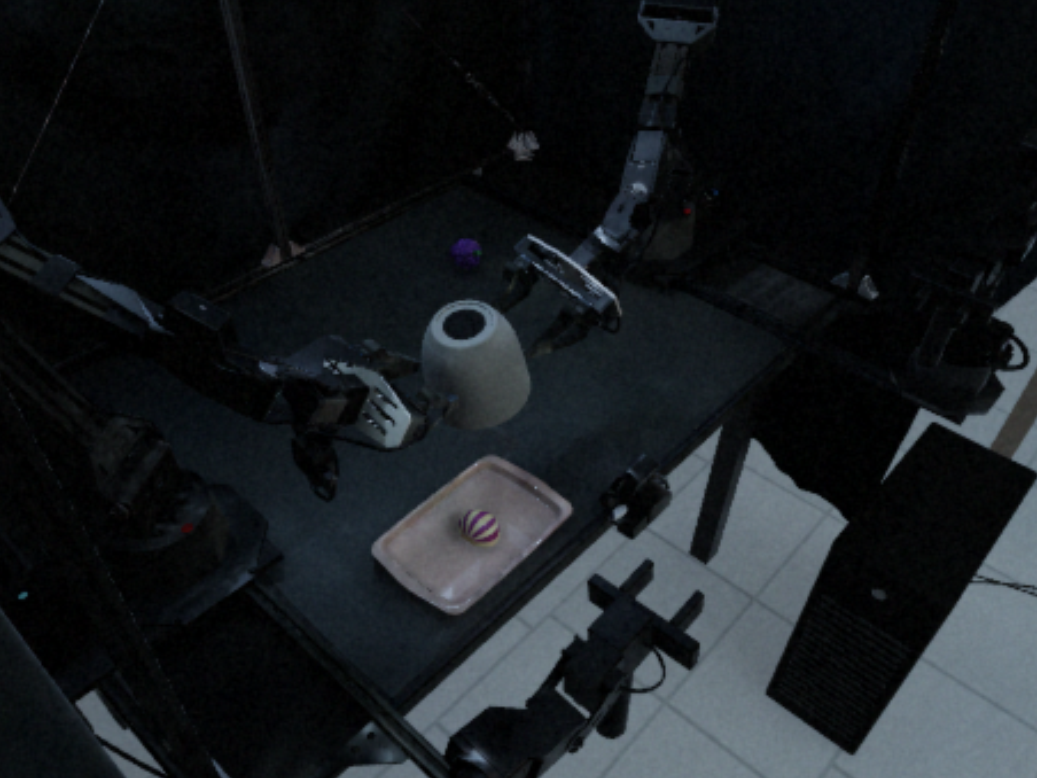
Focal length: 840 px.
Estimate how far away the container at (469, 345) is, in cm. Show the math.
Real span: about 14.7 cm
Edge pixels: (452, 303), (493, 426)
Span in the image = sqrt((493 - 452)^2 + (426 - 303)^2) = 130 px
Distance from the camera = focal length * real span / span in the image = 840 * 14.7 / 130 = 95.0 cm
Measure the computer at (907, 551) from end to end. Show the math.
Real span: about 62.5 cm
Edge pixels: (797, 718), (979, 445)
Span in the image = sqrt((979 - 797)^2 + (718 - 445)^2) = 328 px
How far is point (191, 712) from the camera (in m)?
0.85
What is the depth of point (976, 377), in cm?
116.3
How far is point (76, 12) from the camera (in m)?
1.01
